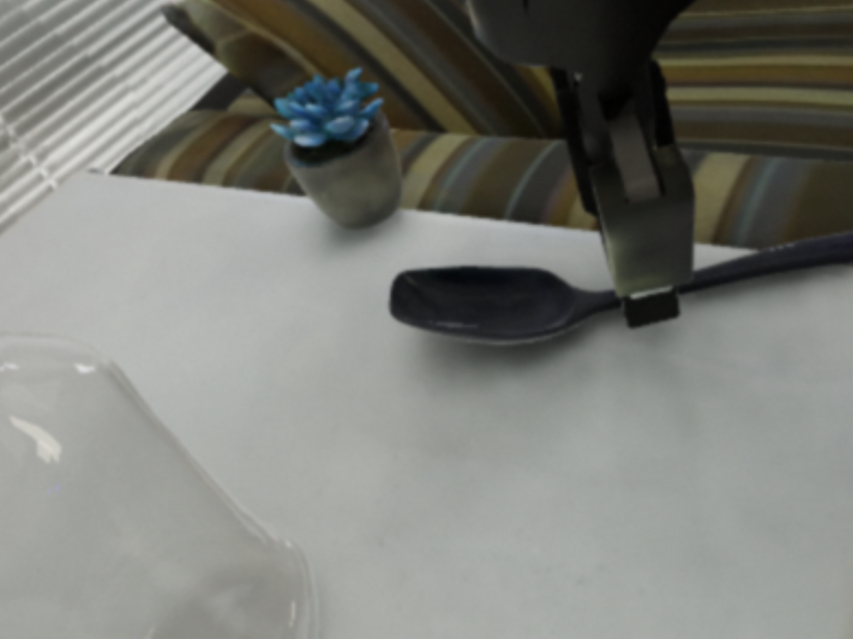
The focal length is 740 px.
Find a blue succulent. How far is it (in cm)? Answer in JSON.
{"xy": [354, 190], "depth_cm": 40.2}
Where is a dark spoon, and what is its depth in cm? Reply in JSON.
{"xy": [478, 293], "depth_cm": 34.8}
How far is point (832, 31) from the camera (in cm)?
85.2
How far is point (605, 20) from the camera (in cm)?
20.4
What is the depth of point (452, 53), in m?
0.727
